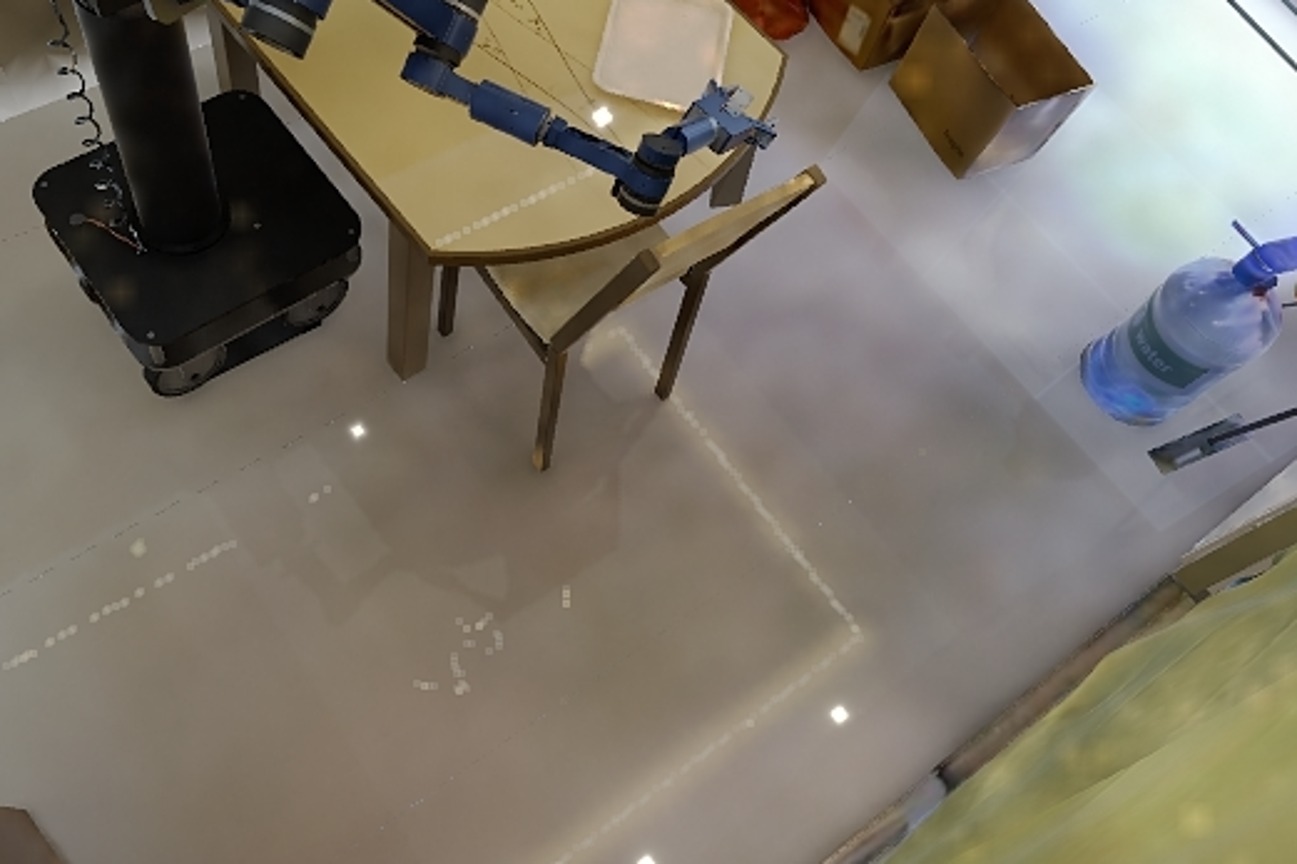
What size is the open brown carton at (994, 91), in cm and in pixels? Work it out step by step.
Actual span ≈ 50.3 cm
Edges: (929, 10), (1040, 148)
Apparent span = √((1040 − 929)² + (148 − 10)²) = 177 px
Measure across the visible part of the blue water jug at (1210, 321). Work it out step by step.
Actual span ≈ 25.7 cm
Edges: (1170, 274), (1246, 363)
Apparent span = √((1246 − 1170)² + (363 − 274)²) = 117 px
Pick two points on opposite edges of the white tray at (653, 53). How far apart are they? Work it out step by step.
Actual span ≈ 22.9 cm
Edges: (605, 30), (724, 60)
Apparent span = √((724 − 605)² + (60 − 30)²) = 123 px
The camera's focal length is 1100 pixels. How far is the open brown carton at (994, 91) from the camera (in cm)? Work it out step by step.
Distance = focal length × actual span / apparent span = 1100 × 50.3 / 177 = 312.6 cm
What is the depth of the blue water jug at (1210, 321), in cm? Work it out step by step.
Distance = focal length × actual span / apparent span = 1100 × 25.7 / 117 = 241.6 cm
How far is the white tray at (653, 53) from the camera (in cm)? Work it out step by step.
Distance = focal length × actual span / apparent span = 1100 × 22.9 / 123 = 204.8 cm
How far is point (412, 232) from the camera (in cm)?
179.5
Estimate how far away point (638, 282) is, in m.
1.72
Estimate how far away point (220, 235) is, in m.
2.20
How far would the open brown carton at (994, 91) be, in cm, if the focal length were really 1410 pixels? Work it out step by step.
Distance = focal length × actual span / apparent span = 1410 × 50.3 / 177 = 400.7 cm
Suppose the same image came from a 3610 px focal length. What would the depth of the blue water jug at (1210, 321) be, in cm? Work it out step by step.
Distance = focal length × actual span / apparent span = 3610 × 25.7 / 117 = 793.0 cm
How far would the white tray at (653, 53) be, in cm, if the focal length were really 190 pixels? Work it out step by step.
Distance = focal length × actual span / apparent span = 190 × 22.9 / 123 = 35.4 cm
